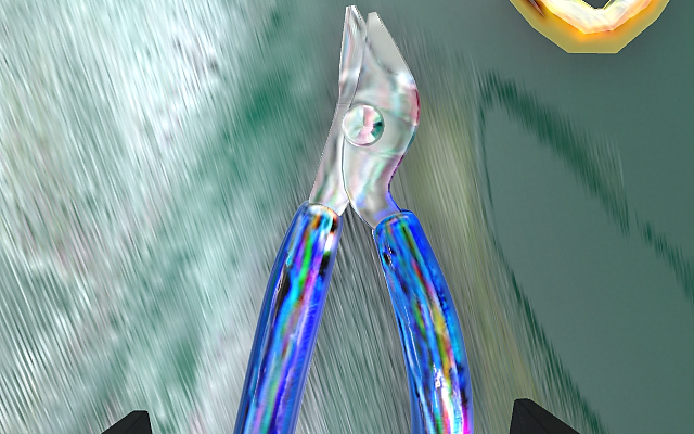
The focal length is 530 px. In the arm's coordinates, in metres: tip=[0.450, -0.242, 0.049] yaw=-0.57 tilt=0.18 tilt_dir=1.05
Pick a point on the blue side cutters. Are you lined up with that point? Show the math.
Blue side cutters: pixel (304, 259)
Spot straight below the gripper: (332, 365)
Error right in the image: about -0.006 m
Error up in the image: about 0.032 m
Image right, in the arm's axes = (cos(yaw), sin(yaw)) = (cos(-0.57), sin(-0.57)) = (0.842, -0.540)
Image up, in the arm's axes = (-sin(yaw), cos(yaw)) = (0.540, 0.842)
Move = error right * image right + error up * image up = -0.006 * (0.842, -0.540) + 0.032 * (0.540, 0.842) = (0.012, 0.030) m
Goal = tip + move = (0.450, -0.242) + (0.012, 0.030) = (0.462, -0.212) m
Distance to move = sqrt(0.012^2 + 0.030^2) = 0.032 m
Lined up (within 0.02 m)? 0.032 >= 0.02, so no
